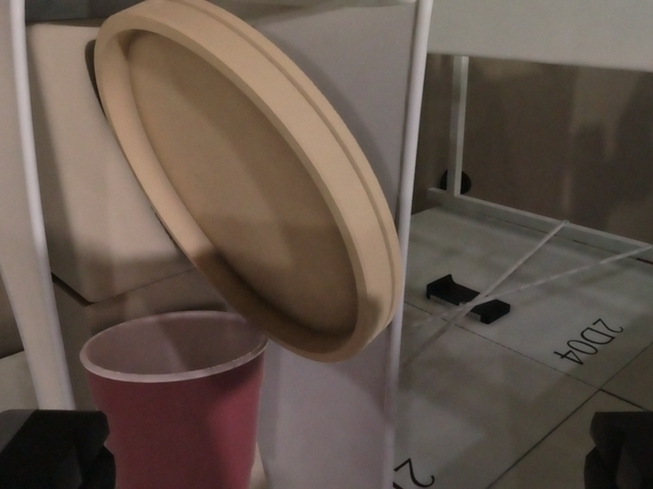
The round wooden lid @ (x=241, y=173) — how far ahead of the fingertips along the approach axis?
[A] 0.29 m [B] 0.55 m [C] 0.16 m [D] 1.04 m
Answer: C
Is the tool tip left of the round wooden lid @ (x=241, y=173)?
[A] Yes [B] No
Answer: B
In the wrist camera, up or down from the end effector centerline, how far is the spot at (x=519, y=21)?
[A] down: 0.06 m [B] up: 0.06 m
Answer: B
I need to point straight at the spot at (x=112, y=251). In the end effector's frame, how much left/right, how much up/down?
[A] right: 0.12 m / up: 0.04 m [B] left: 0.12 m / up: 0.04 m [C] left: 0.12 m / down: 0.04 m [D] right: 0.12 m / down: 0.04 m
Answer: C
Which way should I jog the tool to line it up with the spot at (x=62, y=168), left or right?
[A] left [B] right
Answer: A
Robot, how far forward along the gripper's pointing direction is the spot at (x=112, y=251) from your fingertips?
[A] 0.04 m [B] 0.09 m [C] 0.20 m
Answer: C
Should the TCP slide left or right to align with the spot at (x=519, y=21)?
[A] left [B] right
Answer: B
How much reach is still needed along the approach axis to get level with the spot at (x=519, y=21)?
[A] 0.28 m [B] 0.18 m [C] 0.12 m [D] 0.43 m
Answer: C
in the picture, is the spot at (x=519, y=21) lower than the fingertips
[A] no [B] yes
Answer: A
